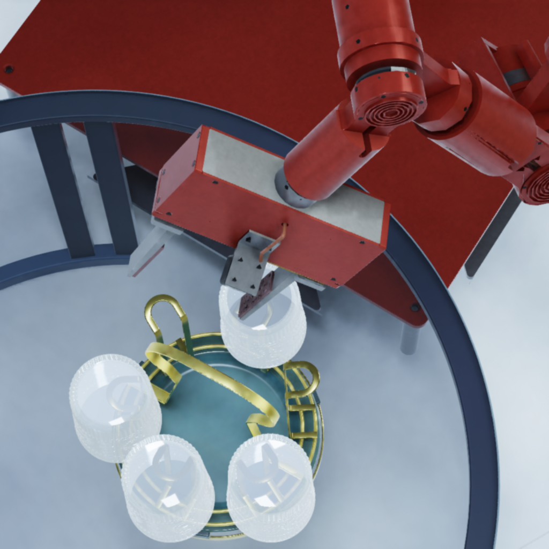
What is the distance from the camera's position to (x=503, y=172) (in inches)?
59.76

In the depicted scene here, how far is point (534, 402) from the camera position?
7.692 feet

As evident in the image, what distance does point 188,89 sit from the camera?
7.218 feet

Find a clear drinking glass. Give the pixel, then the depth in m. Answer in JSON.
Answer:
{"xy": [161, 494], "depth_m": 1.689}

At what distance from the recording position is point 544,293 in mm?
2392

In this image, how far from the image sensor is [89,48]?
2.219 meters

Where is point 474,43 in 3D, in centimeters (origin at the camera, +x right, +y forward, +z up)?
(16.2, 161.4, 18.7)

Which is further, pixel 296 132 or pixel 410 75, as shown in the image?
pixel 296 132

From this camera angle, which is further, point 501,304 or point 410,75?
point 501,304

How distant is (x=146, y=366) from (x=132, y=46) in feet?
1.569

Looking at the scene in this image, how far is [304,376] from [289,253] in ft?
1.282

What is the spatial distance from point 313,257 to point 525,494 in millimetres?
873

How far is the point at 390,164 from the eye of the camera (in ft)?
7.104

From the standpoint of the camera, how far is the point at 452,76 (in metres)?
1.431

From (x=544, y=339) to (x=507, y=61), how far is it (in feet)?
2.641

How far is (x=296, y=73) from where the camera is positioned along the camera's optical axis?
220.5 cm

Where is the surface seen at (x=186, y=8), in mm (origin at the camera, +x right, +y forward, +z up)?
(-98, 2235, 299)

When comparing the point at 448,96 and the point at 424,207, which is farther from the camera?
the point at 424,207
